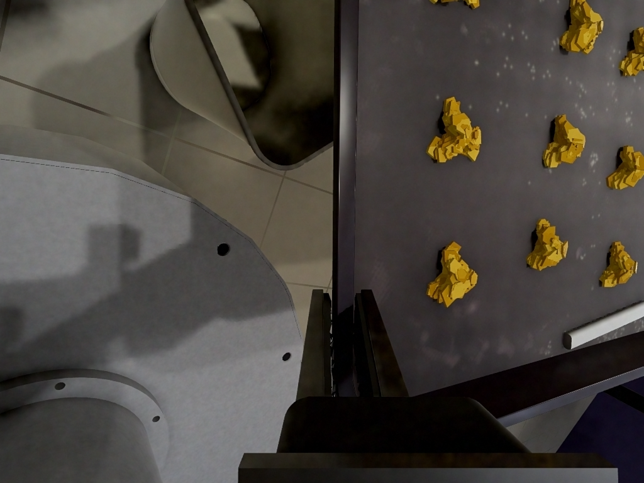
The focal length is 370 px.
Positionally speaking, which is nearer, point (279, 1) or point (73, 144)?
point (73, 144)

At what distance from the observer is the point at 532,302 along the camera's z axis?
0.202 meters

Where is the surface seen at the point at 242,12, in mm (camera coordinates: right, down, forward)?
(-111, -319, 514)

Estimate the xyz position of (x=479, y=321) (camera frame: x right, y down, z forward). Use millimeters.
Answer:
(80, 41, 187)

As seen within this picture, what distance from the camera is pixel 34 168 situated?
0.235 metres

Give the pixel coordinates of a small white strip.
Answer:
(570,338)

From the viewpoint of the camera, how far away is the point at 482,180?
174 mm

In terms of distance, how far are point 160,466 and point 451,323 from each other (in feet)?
1.071

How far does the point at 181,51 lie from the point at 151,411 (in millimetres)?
337

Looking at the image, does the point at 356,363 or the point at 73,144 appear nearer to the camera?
the point at 356,363

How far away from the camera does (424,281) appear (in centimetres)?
16.9

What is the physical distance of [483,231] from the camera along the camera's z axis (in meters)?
0.179

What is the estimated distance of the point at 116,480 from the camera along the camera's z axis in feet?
0.769

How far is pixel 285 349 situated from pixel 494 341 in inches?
10.47

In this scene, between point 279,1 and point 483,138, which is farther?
point 279,1

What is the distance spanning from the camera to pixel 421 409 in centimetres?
4.0

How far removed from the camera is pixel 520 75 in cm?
17.4

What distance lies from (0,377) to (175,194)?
6.94 inches
